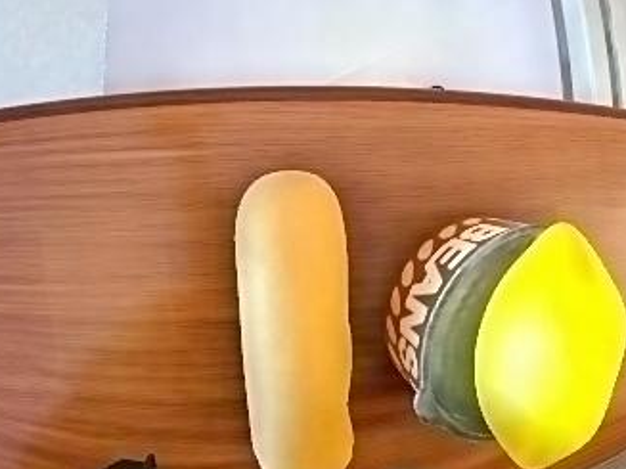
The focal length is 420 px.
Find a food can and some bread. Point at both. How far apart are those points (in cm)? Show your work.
Food can: pixel (448, 249), depth ≈ 11.2 cm
Bread: pixel (284, 291), depth ≈ 9.1 cm
Offset in the image plane ≈ 4.4 cm
Depth offset = 11.2 - 9.1 = 2.1 cm
Total distance = √(offset in the image plane² + depth offset²) = √(4.4² + 2.1²) = 4.9 cm
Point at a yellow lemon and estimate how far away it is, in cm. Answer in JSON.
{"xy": [538, 410], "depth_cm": 7.5}
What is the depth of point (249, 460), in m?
0.127
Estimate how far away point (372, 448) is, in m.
0.135
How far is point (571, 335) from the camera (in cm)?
7.3
